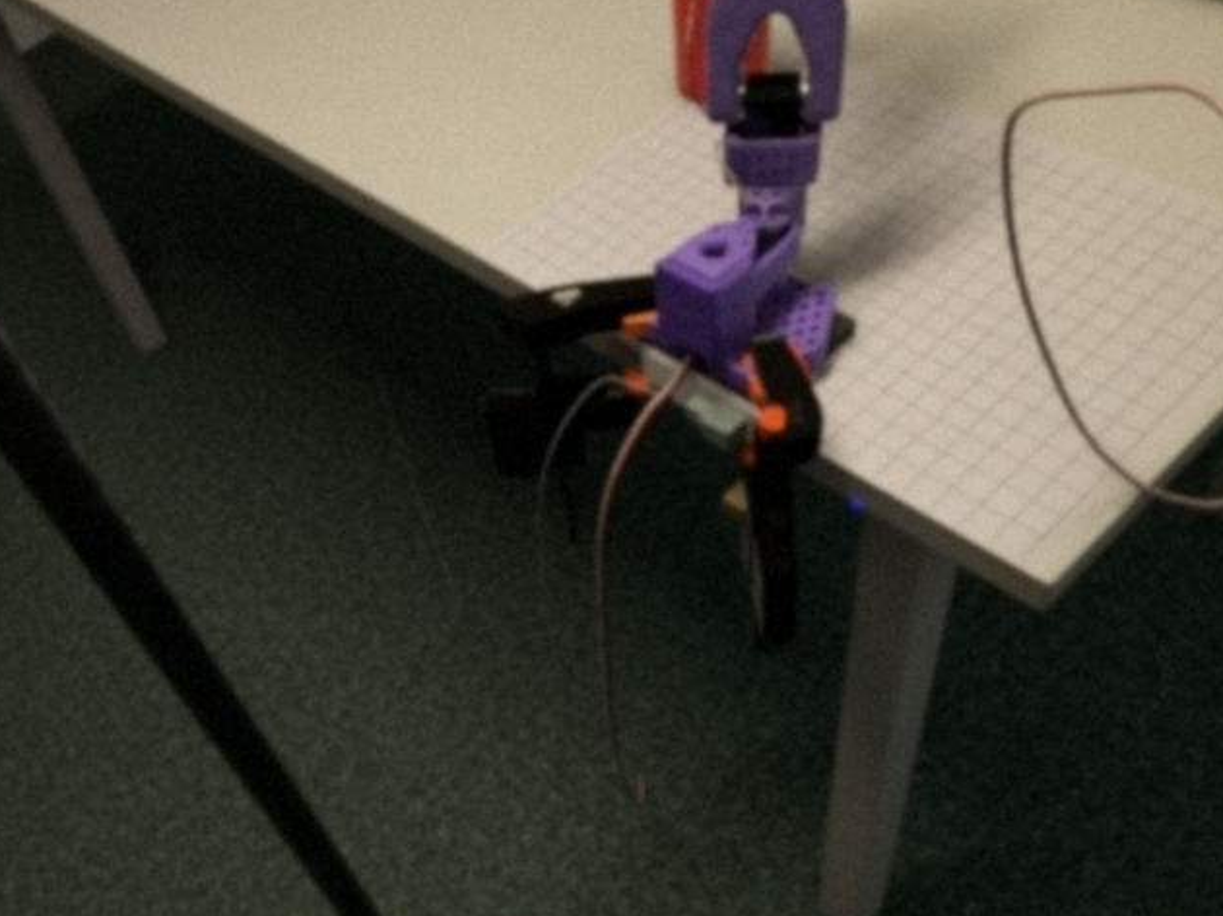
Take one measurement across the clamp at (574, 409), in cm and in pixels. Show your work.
Physical span ≈ 10.2 cm
Opposite edges: (481, 412), (638, 408)
Apparent span = √((638 − 481)² + (412 − 408)²) = 157 px
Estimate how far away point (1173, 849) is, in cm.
123.1
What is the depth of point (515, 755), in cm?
144.1
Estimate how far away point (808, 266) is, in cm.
76.2
